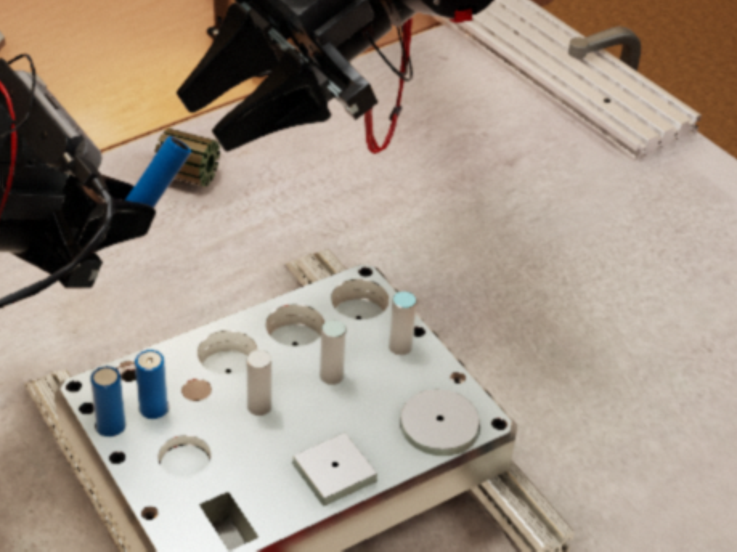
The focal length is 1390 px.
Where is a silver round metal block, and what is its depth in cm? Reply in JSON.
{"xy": [424, 418], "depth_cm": 88.1}
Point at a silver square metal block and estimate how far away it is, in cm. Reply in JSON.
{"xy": [333, 477], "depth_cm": 84.1}
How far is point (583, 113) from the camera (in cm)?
123.0
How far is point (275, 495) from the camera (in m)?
0.839
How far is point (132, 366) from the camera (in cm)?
91.9
